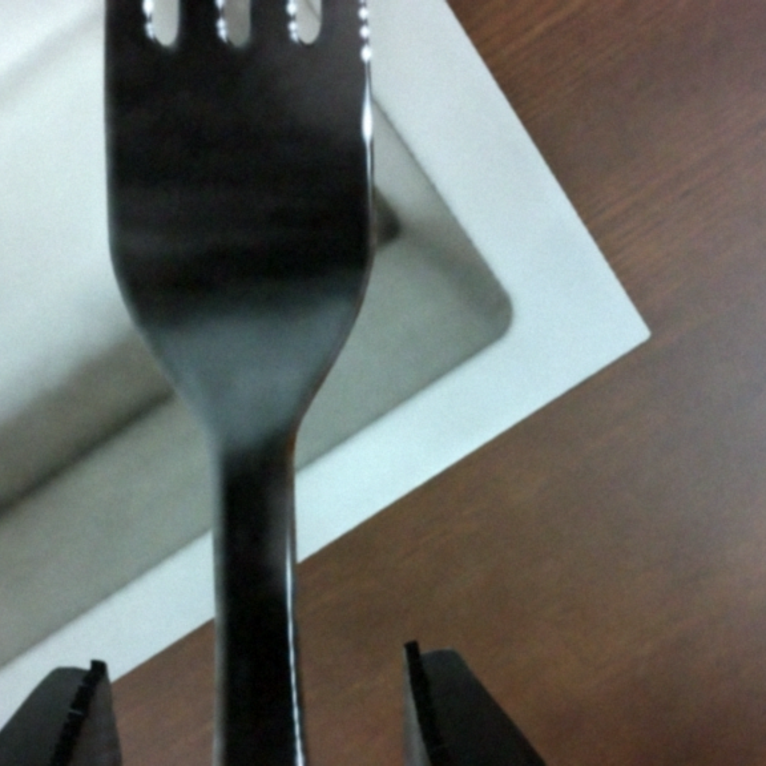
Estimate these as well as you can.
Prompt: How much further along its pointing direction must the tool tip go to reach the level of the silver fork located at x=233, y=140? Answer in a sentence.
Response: To be level with the silver fork located at x=233, y=140, the gripper must still advance 34 millimetres.

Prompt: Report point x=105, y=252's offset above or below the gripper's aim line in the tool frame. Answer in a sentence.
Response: In the gripper's frame, the vertical correction needed to align with point x=105, y=252 is 20 millimetres down.

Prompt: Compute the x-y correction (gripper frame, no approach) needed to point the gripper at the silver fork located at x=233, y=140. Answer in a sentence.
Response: The in-plane displacement from the gripper axis to the silver fork located at x=233, y=140 amounts to 1 millimetre to the left and 40 millimetres up.

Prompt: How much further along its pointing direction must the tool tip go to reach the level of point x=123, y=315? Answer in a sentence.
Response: To be level with point x=123, y=315, the gripper must still advance 151 millimetres.

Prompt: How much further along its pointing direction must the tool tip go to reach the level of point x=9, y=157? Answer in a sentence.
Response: To be level with point x=9, y=157, the gripper must still advance 154 millimetres.

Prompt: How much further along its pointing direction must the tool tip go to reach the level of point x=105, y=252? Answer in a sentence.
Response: To be level with point x=105, y=252, the gripper must still advance 152 millimetres.

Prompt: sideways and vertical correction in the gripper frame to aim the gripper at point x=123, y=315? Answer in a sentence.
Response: In the tool frame, pointing the fingers straight at point x=123, y=315 calls for a shift of 28 millimetres left and 34 millimetres down.

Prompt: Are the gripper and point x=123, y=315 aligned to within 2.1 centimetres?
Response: No

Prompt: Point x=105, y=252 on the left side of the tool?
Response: Yes

